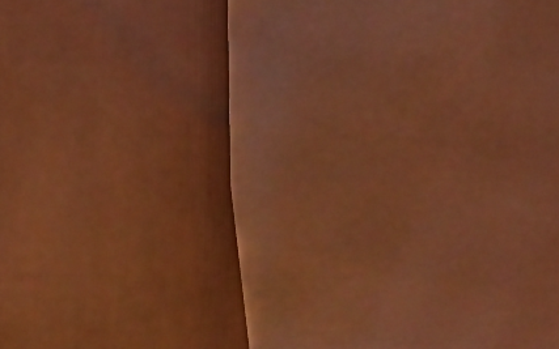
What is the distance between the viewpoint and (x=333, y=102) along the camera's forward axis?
12.6 centimetres

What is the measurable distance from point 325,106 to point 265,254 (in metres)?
0.021

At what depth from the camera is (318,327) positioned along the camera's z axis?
0.498 ft

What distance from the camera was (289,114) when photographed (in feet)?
0.414

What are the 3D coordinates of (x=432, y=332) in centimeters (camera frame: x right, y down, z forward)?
(1.8, 1.8, 15.7)

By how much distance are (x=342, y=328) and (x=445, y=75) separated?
38 millimetres

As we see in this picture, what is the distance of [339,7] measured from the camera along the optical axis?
118mm

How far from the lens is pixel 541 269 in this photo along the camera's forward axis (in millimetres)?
152

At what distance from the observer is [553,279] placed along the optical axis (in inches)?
6.03

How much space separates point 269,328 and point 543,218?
3.2 centimetres

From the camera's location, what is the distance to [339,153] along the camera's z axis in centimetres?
13.1

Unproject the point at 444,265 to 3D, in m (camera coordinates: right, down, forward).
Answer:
(0.018, 0.010, 0.148)

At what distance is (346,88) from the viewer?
0.125 metres

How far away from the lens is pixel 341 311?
0.150m

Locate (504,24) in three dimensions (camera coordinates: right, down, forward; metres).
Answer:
(0.020, -0.013, 0.123)
